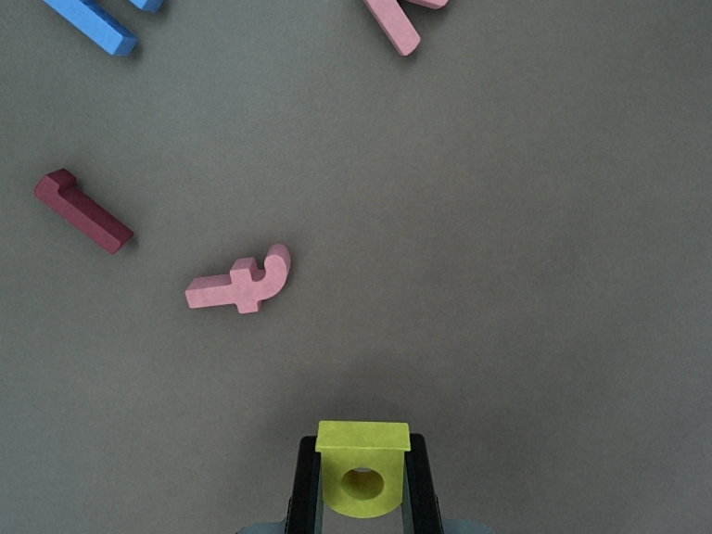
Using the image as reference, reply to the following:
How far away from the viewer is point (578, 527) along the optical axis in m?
0.225

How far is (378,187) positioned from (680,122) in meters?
0.096

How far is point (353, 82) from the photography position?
154mm

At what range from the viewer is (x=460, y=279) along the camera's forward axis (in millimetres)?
179

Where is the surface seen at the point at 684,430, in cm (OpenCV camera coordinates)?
(13.3, 6.6, 20.5)

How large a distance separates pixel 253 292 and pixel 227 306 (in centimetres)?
2.0

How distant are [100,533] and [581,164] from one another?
9.70 inches

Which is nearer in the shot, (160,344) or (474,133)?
(474,133)

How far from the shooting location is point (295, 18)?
147 mm

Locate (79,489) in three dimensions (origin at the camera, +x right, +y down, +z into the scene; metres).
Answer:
(-0.117, 0.094, 0.214)

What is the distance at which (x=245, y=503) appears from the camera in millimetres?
218

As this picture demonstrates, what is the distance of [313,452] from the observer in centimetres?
13.3

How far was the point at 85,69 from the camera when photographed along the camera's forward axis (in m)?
0.152

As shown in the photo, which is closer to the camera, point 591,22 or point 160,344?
point 591,22

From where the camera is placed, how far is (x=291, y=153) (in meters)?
0.162

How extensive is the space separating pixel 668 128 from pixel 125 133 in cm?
17.1
